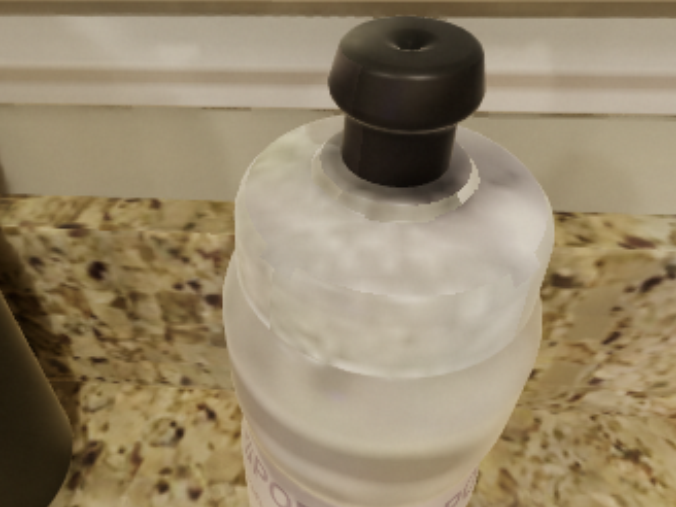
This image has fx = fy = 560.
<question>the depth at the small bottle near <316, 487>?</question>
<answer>Roughly 12.2 centimetres.</answer>
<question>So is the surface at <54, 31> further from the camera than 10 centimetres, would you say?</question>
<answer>yes</answer>
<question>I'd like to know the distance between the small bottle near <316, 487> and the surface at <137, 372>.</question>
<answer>Close to 16.3 centimetres.</answer>
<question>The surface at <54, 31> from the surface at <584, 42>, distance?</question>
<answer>Best guess: 14.8 centimetres.</answer>
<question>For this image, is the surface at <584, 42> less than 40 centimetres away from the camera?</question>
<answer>yes</answer>
